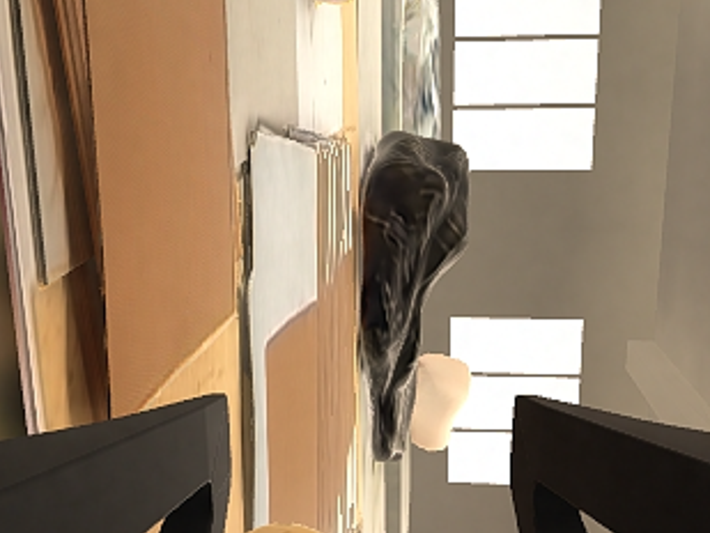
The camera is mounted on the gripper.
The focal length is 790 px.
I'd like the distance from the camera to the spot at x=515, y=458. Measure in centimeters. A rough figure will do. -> 11 cm
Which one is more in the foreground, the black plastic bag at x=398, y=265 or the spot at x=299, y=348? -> The spot at x=299, y=348
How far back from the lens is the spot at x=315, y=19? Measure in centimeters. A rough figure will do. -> 62 cm
